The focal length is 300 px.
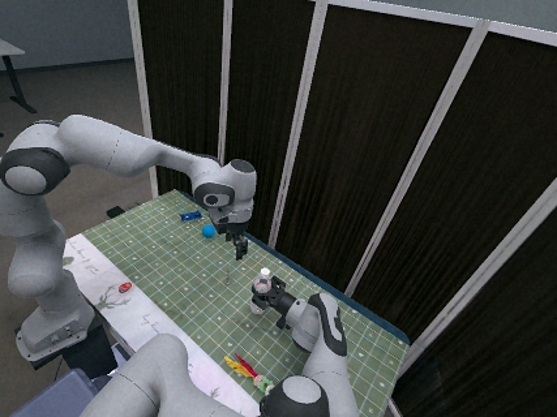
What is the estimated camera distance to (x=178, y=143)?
193.1cm

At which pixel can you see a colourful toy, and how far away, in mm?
(258, 381), 946 mm

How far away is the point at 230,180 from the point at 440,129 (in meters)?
1.019

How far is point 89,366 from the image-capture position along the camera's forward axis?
3.572 feet

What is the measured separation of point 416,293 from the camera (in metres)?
1.448

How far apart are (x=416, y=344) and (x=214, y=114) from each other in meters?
1.629

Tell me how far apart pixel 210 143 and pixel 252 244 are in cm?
80.3

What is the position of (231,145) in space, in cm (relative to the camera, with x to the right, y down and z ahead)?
(-29.8, -39.7, 185.9)

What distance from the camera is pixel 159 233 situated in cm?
141.4

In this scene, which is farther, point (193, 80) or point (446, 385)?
point (193, 80)

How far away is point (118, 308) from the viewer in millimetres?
1084

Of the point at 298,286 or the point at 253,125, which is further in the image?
the point at 253,125

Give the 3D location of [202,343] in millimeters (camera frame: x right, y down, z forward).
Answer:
(-268, 476, 1038)

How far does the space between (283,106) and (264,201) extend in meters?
0.612

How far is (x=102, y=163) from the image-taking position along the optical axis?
0.643 m

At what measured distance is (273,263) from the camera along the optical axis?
1.383 metres

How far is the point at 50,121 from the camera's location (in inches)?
26.47

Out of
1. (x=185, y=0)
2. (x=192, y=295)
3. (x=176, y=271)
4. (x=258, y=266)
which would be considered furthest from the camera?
(x=185, y=0)
